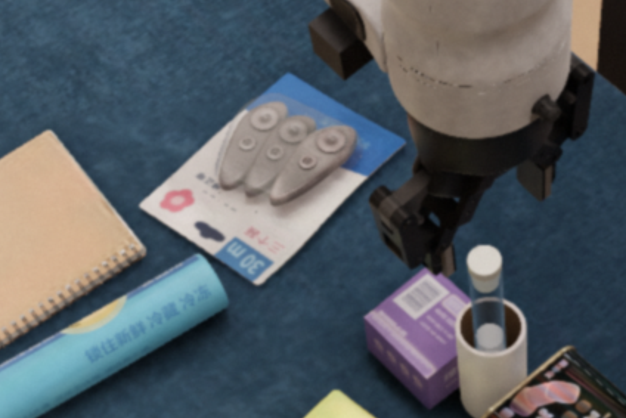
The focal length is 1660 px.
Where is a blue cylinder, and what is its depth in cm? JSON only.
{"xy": [120, 337], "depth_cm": 121.4}
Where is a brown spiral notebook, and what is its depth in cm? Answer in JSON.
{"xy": [15, 250], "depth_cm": 130.6}
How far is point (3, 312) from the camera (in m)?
1.28
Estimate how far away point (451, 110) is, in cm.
77.5
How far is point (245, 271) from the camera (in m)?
1.27
